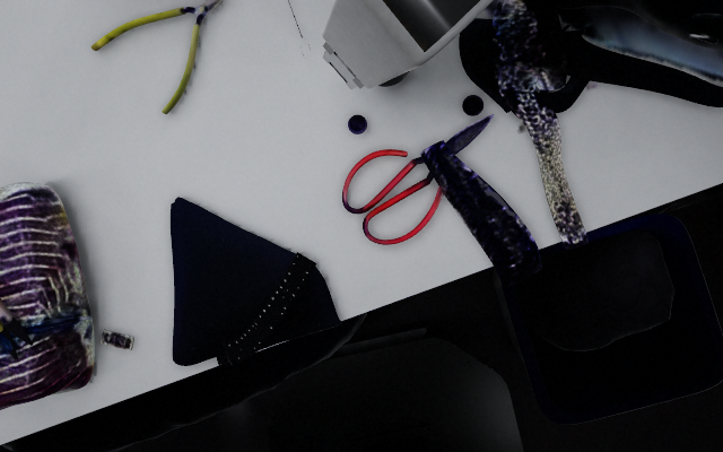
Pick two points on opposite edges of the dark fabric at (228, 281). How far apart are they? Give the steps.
Physical size ≈ 16.6 cm
Opposite edges: (174, 283), (325, 280)
Size in the image = √((325 − 174)² + (283 − 280)²) = 151 px
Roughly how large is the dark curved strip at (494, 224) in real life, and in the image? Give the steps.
Physical size ≈ 16.9 cm
Opposite edges: (440, 141), (528, 277)
Size in the image = √((528 − 440)² + (277 − 141)²) = 162 px
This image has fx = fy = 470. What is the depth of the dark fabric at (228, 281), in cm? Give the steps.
Distance = focal length × physical size ÷ size in the image = 470 × 16.6 ÷ 151 = 51.7 cm
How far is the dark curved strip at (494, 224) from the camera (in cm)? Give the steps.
Distance = focal length × physical size ÷ size in the image = 470 × 16.9 ÷ 162 = 49.0 cm
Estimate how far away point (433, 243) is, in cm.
50.0
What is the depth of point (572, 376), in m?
1.03
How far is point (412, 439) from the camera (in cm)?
95.9
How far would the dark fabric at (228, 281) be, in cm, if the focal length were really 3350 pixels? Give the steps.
Distance = focal length × physical size ÷ size in the image = 3350 × 16.6 ÷ 151 = 368.3 cm
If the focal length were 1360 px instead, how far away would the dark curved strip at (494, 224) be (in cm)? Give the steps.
Distance = focal length × physical size ÷ size in the image = 1360 × 16.9 ÷ 162 = 141.9 cm
